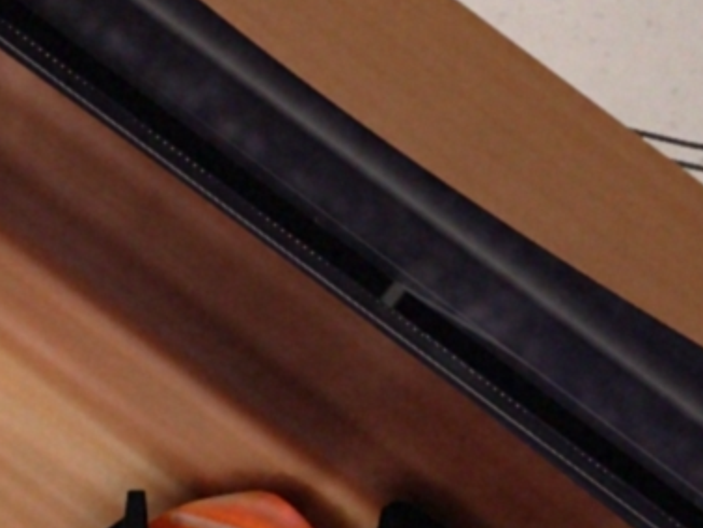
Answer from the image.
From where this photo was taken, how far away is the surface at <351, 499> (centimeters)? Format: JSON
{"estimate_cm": 12.4}

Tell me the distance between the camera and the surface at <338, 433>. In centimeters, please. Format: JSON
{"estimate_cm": 12.2}

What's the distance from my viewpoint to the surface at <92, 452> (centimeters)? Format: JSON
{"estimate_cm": 11.6}

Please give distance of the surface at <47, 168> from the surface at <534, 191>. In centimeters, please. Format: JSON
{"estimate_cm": 8.4}

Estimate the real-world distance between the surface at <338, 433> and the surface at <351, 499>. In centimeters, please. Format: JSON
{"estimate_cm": 1.2}

